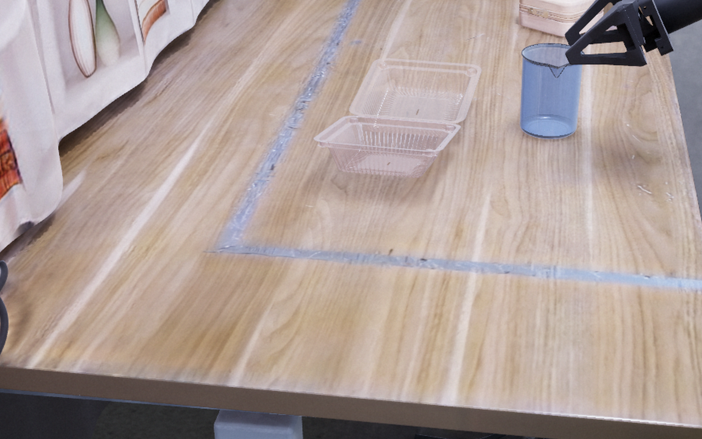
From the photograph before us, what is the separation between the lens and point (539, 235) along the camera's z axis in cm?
111.2

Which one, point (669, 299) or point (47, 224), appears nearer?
point (669, 299)

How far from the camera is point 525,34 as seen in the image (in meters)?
1.652

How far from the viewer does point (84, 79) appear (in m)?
1.303

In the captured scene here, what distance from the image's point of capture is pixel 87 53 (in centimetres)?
130.9

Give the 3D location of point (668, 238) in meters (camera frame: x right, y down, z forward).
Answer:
(0.312, 0.019, 1.099)

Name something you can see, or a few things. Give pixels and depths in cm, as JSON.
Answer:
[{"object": "transparent measuring cup", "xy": [541, 64], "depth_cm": 127.1}, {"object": "clear clamshell container", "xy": [379, 119], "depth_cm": 130.1}]

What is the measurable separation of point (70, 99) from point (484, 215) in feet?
1.591

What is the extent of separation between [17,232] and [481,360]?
0.462m

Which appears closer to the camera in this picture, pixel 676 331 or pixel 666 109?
pixel 676 331

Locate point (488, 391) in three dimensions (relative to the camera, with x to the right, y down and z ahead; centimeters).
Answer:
(10.9, 13.6, 88.6)

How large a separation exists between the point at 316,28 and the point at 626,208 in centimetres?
68.7

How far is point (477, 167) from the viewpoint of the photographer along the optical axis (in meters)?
1.253

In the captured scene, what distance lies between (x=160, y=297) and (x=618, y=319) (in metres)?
0.407

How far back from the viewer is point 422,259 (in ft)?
3.521

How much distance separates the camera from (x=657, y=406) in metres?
0.863

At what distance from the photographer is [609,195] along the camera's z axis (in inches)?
46.66
